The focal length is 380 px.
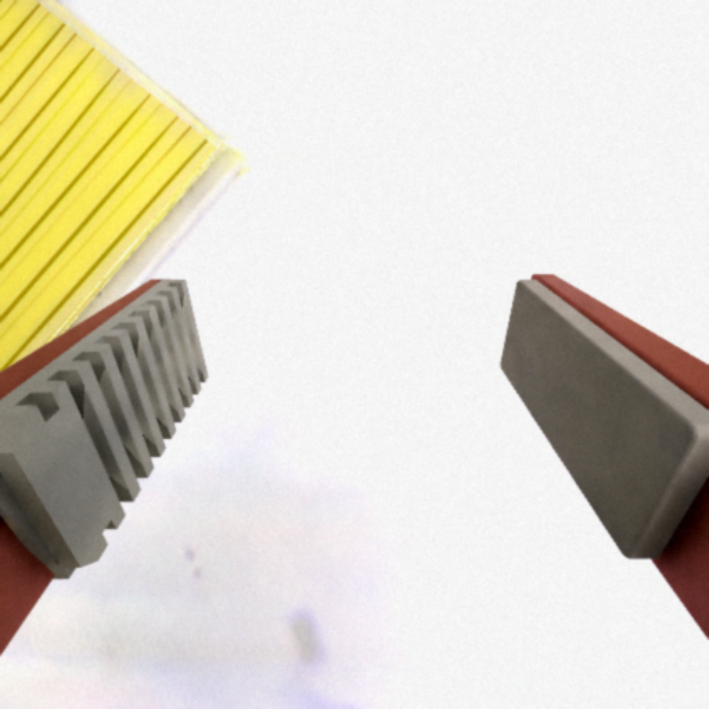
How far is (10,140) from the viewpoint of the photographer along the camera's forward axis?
10.30 inches

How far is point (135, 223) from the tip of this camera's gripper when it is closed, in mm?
241

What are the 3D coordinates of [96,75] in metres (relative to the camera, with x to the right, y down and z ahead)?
(-0.174, -0.188, 0.259)

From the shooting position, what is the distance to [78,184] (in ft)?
0.835

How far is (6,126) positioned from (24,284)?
11.2 centimetres

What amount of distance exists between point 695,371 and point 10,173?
14.49 inches

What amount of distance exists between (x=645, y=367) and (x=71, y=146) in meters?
0.339

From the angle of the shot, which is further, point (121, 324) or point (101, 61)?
point (101, 61)

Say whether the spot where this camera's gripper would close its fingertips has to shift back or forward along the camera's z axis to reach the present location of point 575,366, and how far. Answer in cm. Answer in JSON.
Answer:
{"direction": "back", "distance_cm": 2.2}

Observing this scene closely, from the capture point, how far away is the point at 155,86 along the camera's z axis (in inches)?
10.11

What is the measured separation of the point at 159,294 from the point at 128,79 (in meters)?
0.289

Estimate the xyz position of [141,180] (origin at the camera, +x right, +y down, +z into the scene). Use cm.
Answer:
(-13.9, -11.3, 25.1)

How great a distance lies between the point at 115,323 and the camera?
1.98 inches

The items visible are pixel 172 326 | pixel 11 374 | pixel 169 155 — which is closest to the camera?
pixel 11 374

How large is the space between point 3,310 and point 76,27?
7.93 inches

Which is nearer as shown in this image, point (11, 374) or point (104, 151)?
point (11, 374)

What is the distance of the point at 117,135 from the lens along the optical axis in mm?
255

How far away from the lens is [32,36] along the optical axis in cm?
26.6

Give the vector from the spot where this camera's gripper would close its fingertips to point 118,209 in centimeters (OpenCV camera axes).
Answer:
(-15.4, -8.9, 17.9)

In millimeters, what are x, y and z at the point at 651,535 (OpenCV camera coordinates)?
(30, 18, 39)

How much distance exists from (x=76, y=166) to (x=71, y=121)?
33mm

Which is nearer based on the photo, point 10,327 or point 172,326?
point 172,326

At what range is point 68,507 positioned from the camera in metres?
0.038

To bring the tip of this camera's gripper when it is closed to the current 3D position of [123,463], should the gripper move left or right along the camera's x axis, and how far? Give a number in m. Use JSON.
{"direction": "left", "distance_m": 0.028}

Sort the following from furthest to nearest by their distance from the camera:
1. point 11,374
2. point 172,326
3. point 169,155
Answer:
point 169,155 → point 172,326 → point 11,374

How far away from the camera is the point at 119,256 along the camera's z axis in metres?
0.248

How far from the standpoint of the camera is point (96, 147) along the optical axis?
255 millimetres
